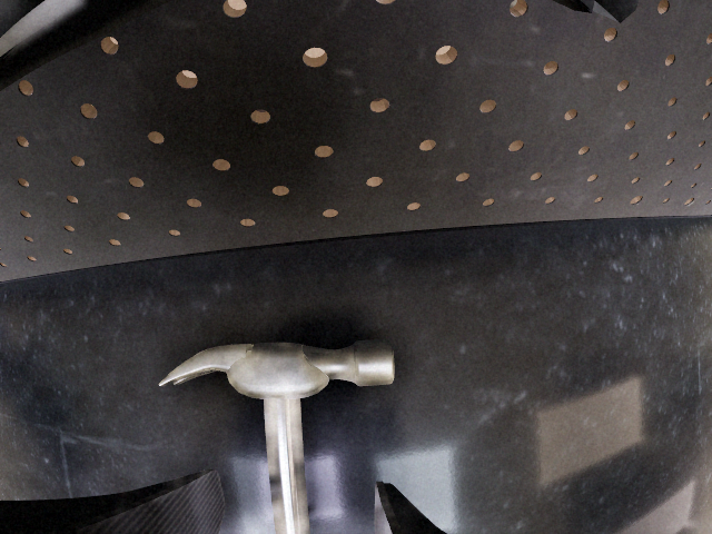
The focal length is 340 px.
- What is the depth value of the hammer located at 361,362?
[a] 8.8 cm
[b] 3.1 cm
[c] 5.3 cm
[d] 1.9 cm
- a
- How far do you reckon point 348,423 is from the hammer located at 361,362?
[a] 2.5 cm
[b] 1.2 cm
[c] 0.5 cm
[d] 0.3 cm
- a
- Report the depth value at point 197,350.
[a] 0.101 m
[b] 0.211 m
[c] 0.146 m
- a
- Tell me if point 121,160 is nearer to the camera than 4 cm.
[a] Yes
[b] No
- b
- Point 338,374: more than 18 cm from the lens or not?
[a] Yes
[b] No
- b
